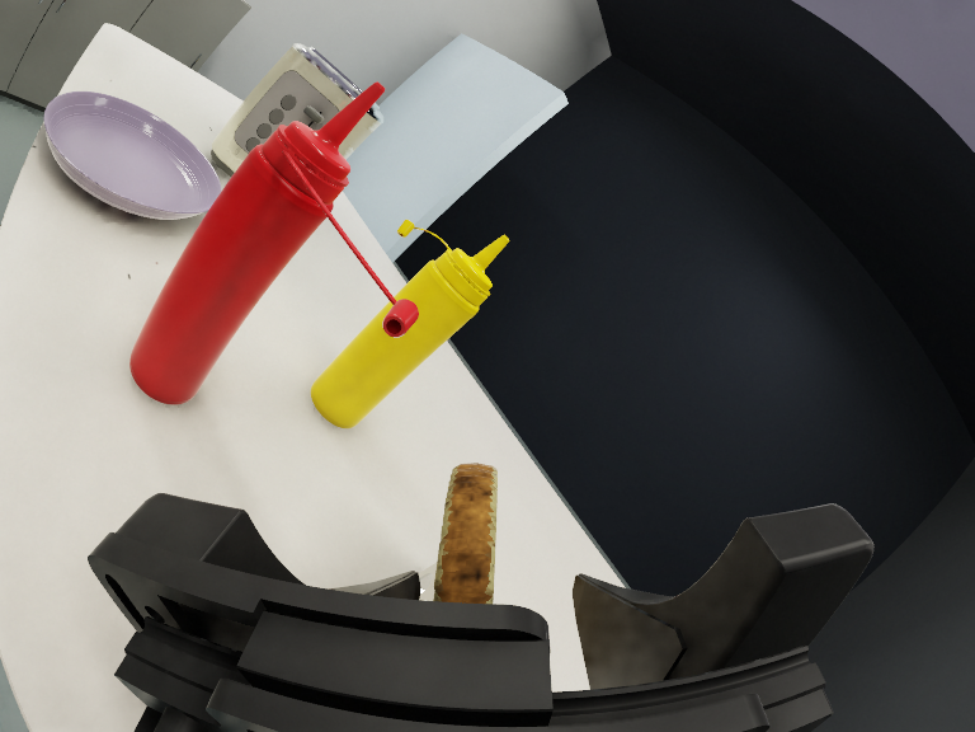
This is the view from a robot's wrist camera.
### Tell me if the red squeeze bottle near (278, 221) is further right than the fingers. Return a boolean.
false

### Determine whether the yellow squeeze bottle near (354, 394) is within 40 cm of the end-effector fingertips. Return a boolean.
true

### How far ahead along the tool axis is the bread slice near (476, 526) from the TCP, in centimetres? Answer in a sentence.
Depth-wise, along the approach, the bread slice near (476, 526) lies in front of the fingers by 0.9 cm.

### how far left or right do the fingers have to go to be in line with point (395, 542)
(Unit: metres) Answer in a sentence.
The lateral offset of point (395, 542) from the gripper fingertips is 0.068 m to the left.

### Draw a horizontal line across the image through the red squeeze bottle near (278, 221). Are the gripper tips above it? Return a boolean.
False.

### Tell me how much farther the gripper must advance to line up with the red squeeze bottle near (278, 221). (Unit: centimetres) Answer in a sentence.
Ignoring sideways offset, the red squeeze bottle near (278, 221) is ahead of the fingertips along the tool axis by 4.9 cm.

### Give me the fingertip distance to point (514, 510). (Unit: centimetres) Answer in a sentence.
The gap between the jaw tips and point (514, 510) is about 30.2 cm.

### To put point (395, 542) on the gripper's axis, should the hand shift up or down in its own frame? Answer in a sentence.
In the tool frame, pointing straight at point (395, 542) requires the gripper to move down.

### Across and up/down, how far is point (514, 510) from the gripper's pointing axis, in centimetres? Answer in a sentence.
Aligning the claw with point (514, 510) in the end effector's frame takes 1.7 cm to the right and 17.5 cm down.

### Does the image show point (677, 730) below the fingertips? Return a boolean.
True.

